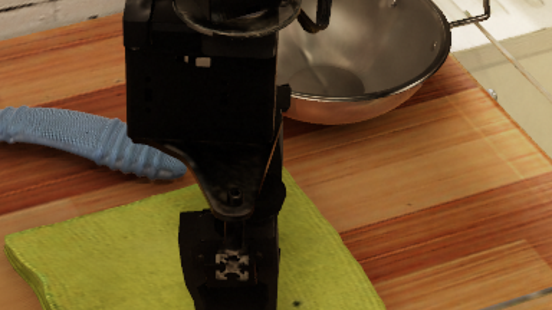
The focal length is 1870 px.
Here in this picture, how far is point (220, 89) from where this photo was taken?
1.893 ft

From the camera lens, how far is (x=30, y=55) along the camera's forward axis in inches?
30.04

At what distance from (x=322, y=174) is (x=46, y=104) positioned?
4.53 inches

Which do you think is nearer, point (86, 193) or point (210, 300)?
point (210, 300)

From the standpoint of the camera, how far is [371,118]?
0.737 meters

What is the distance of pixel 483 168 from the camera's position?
0.714 metres

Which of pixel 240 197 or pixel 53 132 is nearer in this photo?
pixel 240 197

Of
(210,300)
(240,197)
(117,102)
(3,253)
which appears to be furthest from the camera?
(117,102)

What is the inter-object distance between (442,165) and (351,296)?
98mm

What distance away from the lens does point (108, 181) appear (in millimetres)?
700

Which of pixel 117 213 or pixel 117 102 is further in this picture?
pixel 117 102

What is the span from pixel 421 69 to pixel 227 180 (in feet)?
0.614

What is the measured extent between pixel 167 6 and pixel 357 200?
153mm

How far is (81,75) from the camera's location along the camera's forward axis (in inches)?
29.65

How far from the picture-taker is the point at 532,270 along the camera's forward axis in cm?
66.7

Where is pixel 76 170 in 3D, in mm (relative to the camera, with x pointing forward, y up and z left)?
(705, -6, 75)

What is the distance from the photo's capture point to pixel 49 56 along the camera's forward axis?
763 millimetres

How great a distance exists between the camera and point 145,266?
65.2cm

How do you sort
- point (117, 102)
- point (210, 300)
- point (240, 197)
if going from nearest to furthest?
point (240, 197) < point (210, 300) < point (117, 102)

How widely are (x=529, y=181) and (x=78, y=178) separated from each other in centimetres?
17.1

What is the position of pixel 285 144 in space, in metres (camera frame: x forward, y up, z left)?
(0.722, 0.004, -0.004)

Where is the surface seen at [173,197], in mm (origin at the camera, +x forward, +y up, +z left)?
(680, -15, 37)

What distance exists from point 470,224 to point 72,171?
0.150 m
